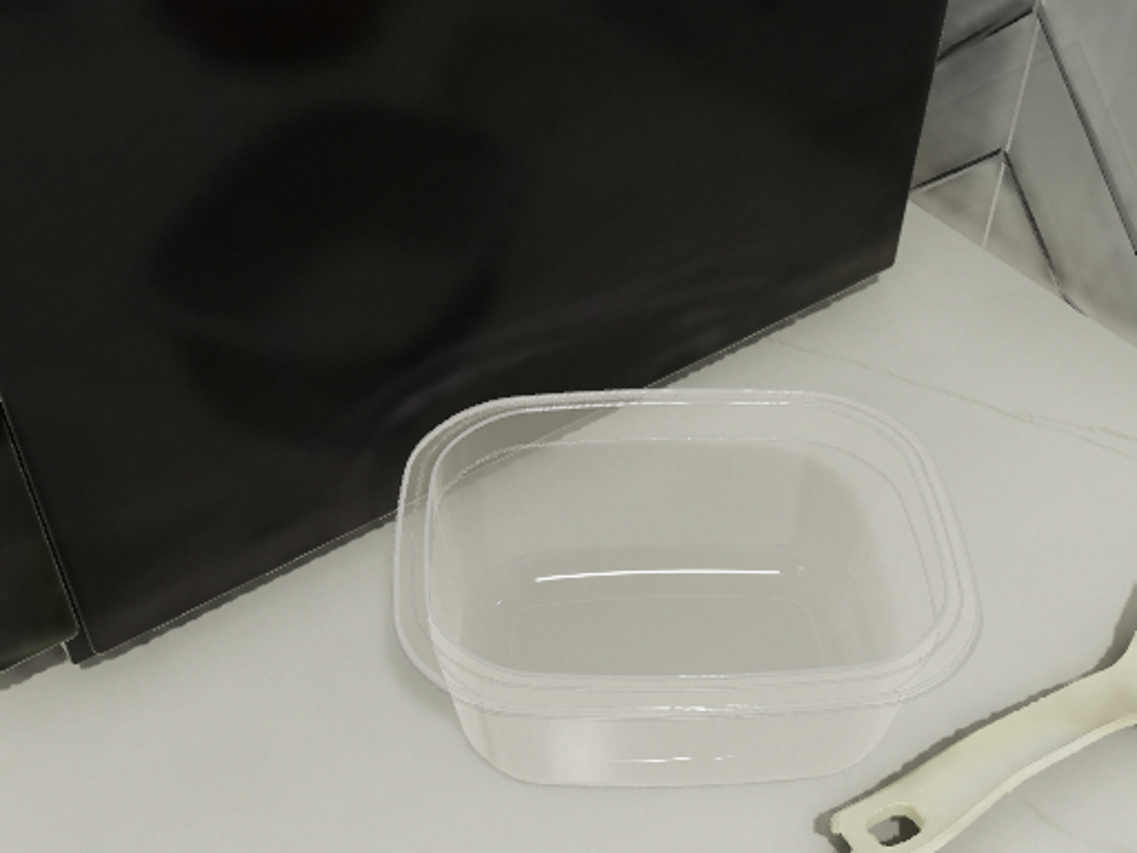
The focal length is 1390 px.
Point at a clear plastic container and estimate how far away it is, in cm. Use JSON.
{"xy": [727, 534], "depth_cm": 44.9}
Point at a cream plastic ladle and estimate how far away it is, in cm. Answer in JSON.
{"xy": [984, 760], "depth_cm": 37.6}
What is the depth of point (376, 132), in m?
0.363
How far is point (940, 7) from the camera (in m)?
0.479
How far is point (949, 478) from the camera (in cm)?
48.9
